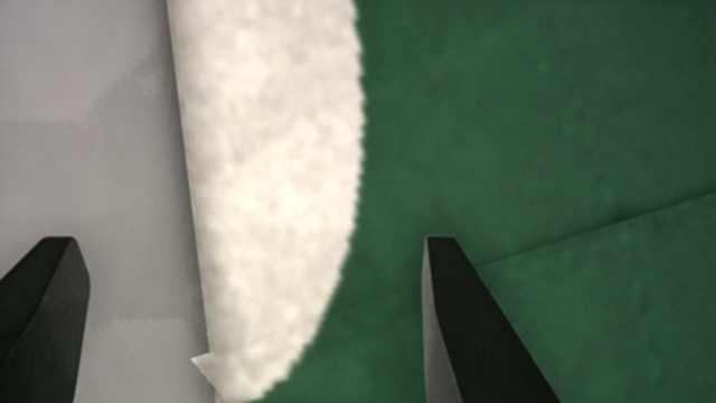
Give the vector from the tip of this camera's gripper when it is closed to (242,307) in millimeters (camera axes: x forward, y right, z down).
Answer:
(21, -5, 9)

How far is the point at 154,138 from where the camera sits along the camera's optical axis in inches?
5.29

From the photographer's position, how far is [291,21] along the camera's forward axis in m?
0.119

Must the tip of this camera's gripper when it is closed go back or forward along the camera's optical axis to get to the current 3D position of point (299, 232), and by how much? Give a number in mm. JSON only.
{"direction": "forward", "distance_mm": 19}

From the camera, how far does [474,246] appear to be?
0.125m

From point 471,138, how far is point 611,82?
0.87 inches

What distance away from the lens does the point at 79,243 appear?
0.456ft

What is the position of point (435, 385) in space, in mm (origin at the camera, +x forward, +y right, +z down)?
(93, 9, 21)

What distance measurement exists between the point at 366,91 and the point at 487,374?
2.10 inches

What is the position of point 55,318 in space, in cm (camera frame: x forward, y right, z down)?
(9.4, -3.5, 1.4)

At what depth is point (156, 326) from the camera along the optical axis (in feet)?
0.472

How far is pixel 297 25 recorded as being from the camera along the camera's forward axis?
119 mm

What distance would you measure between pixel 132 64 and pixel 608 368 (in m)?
0.090

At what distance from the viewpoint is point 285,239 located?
4.92 inches

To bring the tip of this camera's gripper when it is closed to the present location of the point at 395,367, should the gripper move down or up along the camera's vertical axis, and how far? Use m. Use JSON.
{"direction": "down", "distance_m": 0.018}

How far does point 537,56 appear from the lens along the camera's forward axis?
12.0cm

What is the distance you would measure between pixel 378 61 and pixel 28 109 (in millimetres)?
58

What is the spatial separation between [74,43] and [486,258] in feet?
0.240

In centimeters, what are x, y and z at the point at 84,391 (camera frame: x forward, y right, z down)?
(14.7, -4.9, 3.4)

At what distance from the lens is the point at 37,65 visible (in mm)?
131

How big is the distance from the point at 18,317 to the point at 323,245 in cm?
4.9

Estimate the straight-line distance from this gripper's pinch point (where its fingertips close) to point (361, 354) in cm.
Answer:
3.0
